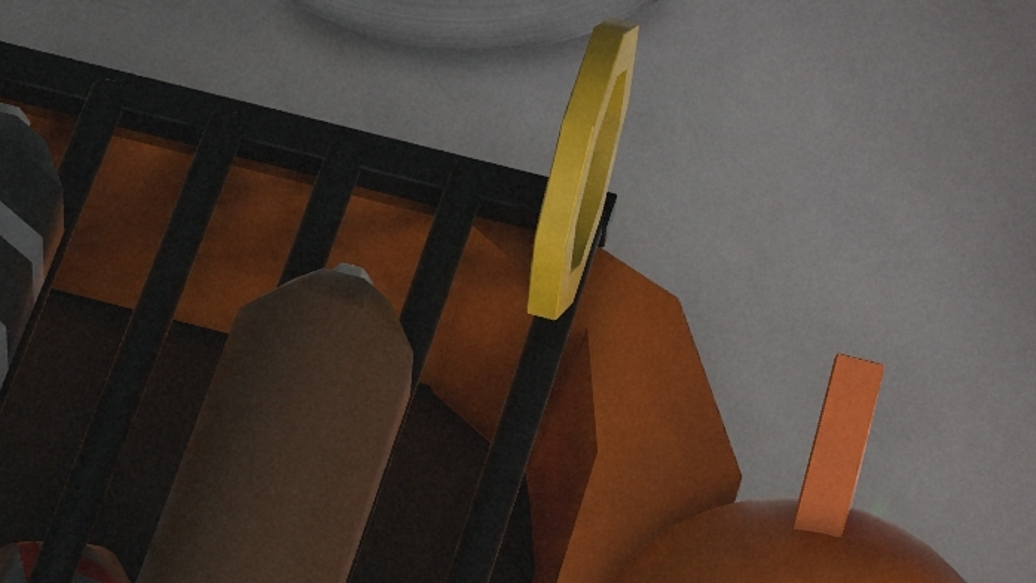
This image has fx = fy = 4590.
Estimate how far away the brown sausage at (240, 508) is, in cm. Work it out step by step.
Physical size ≈ 2.3 cm
Endpoints: (172, 485), (356, 549)
Size in pixels = √((356 - 172)² + (549 - 485)²) = 195 px
Depth = focal length × physical size / size in pixels = 4590 × 2.3 / 195 = 54.1 cm
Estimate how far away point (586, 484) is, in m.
0.569
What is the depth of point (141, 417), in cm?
60.7
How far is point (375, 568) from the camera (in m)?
0.595
